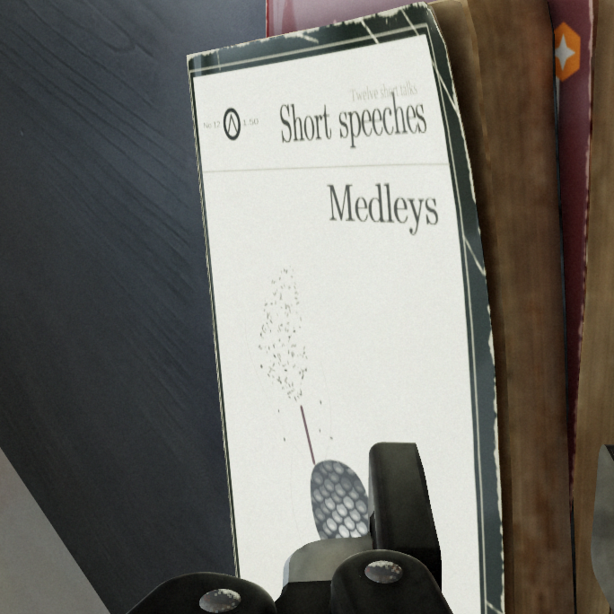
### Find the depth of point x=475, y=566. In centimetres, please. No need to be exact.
21

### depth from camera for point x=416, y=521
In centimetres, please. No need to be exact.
14

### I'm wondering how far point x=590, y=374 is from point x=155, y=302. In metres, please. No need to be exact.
0.22

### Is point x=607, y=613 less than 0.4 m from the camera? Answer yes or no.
Yes

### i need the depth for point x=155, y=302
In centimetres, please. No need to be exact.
39

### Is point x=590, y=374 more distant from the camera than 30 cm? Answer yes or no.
No

